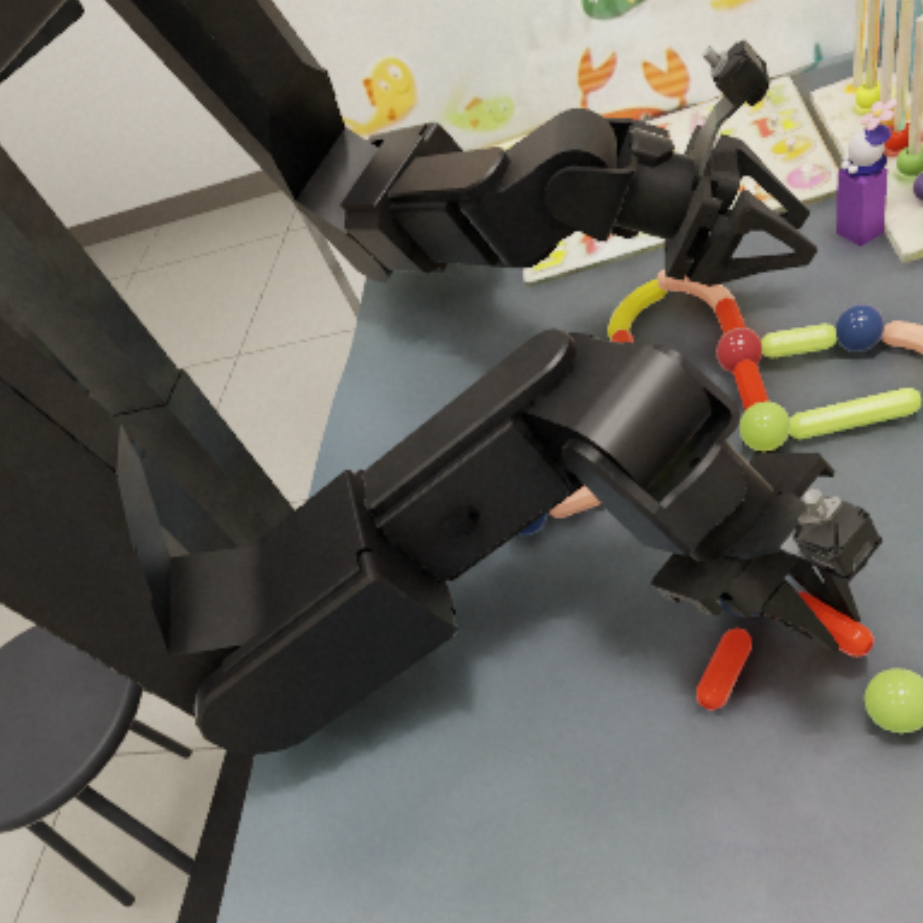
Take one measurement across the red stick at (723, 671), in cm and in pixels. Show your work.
Real size ~ 5.5 cm
Endpoints: (705, 708), (744, 629)
Size in the image = sqrt((744 - 705)**2 + (708 - 629)**2) = 88 px
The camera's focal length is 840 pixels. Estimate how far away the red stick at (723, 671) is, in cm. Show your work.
Distance from the camera = focal length * real size / size in the image = 840 * 5.5 / 88 = 52.5 cm
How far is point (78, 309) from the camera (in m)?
0.621
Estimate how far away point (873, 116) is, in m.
0.652
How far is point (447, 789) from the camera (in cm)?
54.3
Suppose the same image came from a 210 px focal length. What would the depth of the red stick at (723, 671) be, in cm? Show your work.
Distance from the camera = focal length * real size / size in the image = 210 * 5.5 / 88 = 13.1 cm
